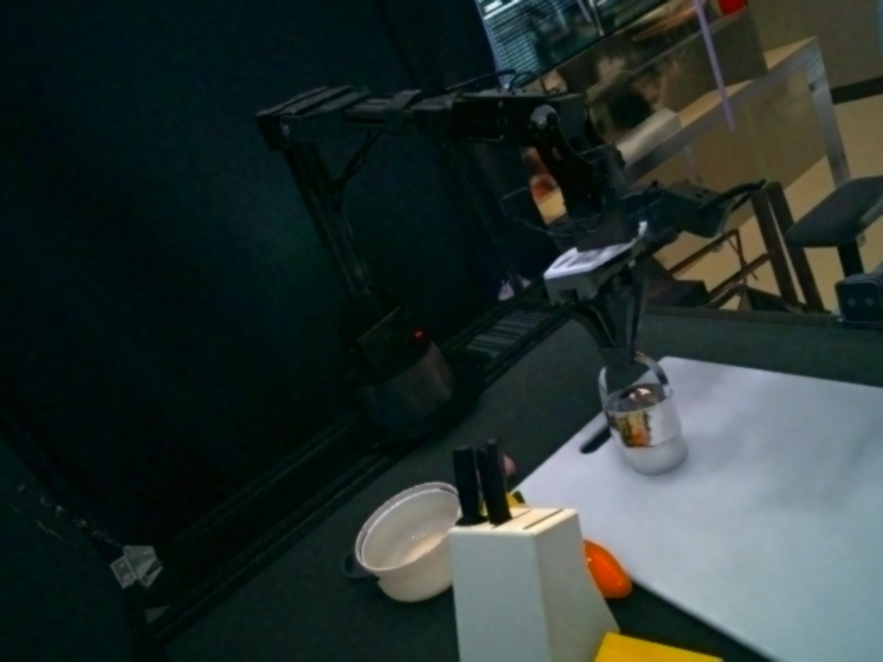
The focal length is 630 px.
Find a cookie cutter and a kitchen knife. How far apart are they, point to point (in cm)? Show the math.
Cookie cutter: pixel (632, 429), depth ≈ 56.1 cm
Kitchen knife: pixel (490, 480), depth ≈ 43.1 cm
Gap across the image ≈ 13.7 cm
Depth gap = 56.1 - 43.1 = 13.0 cm
Total distance = √(gap across the image² + depth gap²) = √(13.7² + 13.0²) = 18.9 cm
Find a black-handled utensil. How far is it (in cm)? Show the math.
Position in the image: (471, 499)
Opposite edges: (468, 445), (472, 525)
Size in pixels = √((472 - 468)² + (525 - 445)²) = 80 px
Real size ≈ 5.4 cm
Depth = focal length × real size / size in pixels = 630 × 5.4 / 80 = 42.5 cm
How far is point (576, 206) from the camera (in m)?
0.53
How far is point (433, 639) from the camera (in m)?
0.54
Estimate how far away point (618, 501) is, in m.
0.57
